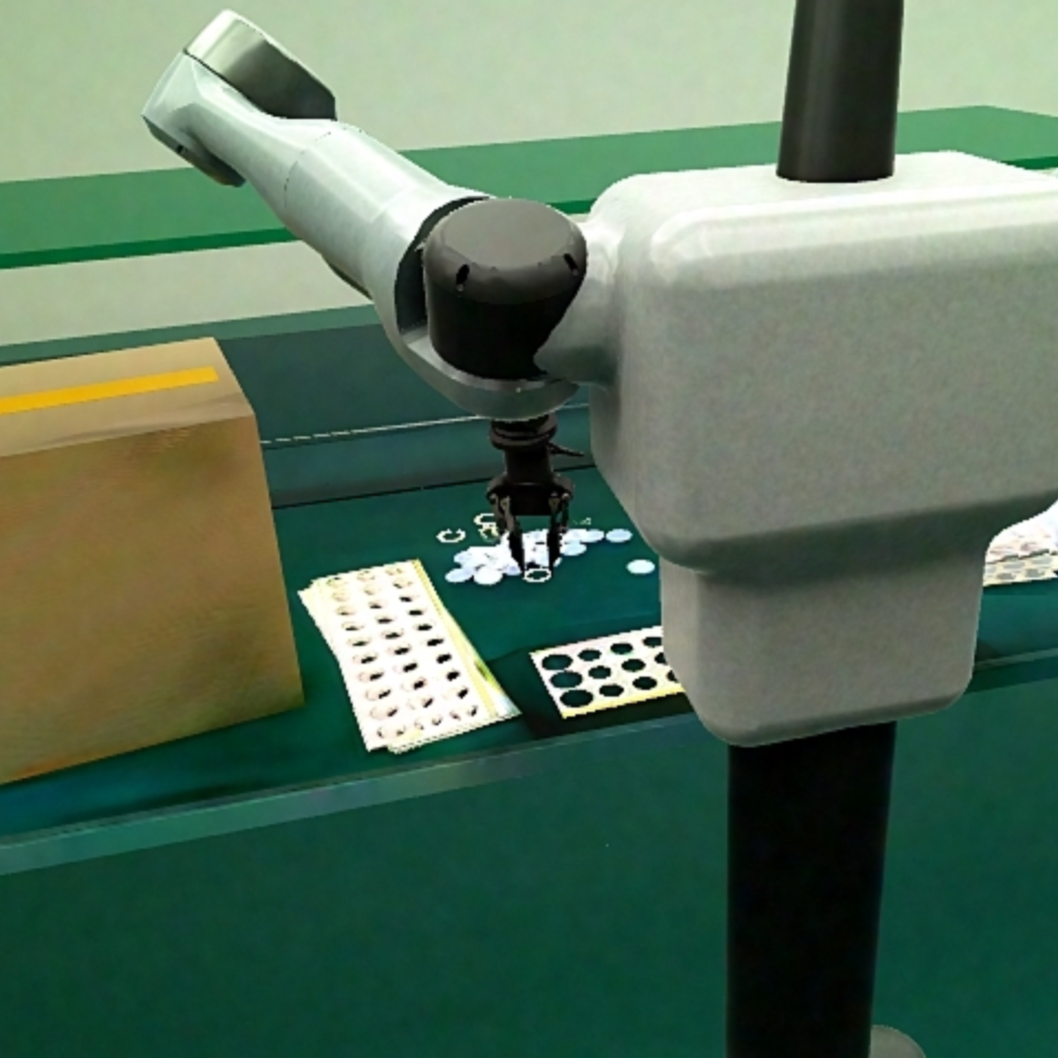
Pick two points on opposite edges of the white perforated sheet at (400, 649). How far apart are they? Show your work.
Physical size ≈ 12.5 cm
Endpoints: (341, 669), (456, 632)
Apparent size = sqrt((456 - 341)^2 + (669 - 632)^2) = 121 px
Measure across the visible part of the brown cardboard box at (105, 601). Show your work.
Physical size ≈ 38.8 cm
Endpoints: (63, 358), (132, 751)
Apparent size = sqrt((132 - 63)^2 + (751 - 358)^2) = 399 px
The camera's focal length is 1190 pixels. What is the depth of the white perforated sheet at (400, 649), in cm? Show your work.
Depth = focal length * physical size / apparent size = 1190 * 12.5 / 121 = 122.9 cm
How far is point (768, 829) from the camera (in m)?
0.911
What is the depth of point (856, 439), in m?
0.720
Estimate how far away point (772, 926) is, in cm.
94.8
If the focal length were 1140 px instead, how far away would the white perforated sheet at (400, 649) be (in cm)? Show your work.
Depth = focal length * physical size / apparent size = 1140 * 12.5 / 121 = 117.8 cm
